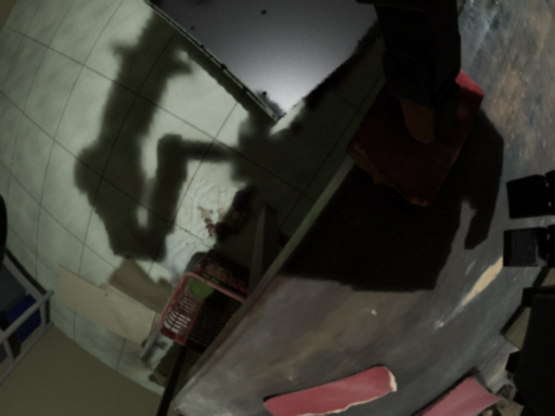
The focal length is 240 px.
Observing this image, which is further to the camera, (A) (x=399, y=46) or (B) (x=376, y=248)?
(B) (x=376, y=248)

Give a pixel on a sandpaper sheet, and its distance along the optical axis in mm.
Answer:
(469, 399), 214 mm

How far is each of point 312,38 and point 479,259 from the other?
0.514 metres

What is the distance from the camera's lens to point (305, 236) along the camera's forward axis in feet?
0.448

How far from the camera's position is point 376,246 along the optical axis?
136mm

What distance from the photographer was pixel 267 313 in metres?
0.146

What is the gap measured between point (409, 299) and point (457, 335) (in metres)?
0.104

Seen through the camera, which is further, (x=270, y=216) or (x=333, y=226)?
(x=270, y=216)

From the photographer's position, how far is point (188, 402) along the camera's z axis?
18.0cm

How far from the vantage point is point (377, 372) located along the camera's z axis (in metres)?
0.167

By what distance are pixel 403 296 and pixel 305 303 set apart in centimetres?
7.2

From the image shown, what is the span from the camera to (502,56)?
0.101m

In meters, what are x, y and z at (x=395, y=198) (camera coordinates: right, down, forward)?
(0.068, -0.005, 0.128)

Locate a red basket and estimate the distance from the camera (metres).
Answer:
(204,278), 0.713 metres

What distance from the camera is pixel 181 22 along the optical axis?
1.345 feet

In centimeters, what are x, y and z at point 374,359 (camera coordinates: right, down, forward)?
(8.2, 12.8, 16.6)

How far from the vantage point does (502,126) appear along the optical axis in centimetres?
11.6

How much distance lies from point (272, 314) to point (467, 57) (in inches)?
8.63

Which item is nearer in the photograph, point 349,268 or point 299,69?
point 349,268
